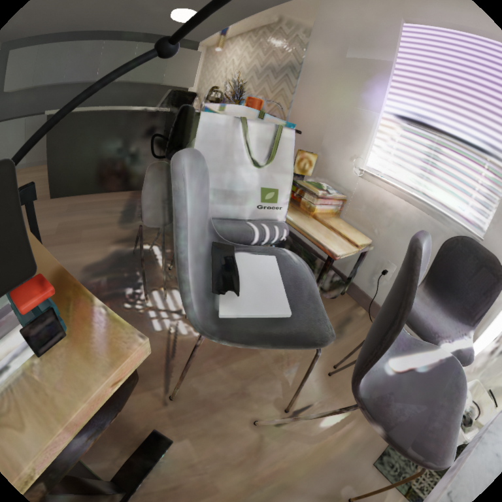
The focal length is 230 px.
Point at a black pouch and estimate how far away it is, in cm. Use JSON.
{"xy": [225, 268], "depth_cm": 69.0}
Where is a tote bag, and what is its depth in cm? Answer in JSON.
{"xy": [264, 148], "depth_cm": 87.6}
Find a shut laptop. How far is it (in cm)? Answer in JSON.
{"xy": [253, 272], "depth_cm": 72.2}
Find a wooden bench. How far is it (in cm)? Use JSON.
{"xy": [335, 242], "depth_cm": 114.9}
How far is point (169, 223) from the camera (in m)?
0.978
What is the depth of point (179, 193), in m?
0.387
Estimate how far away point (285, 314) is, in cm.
59.6
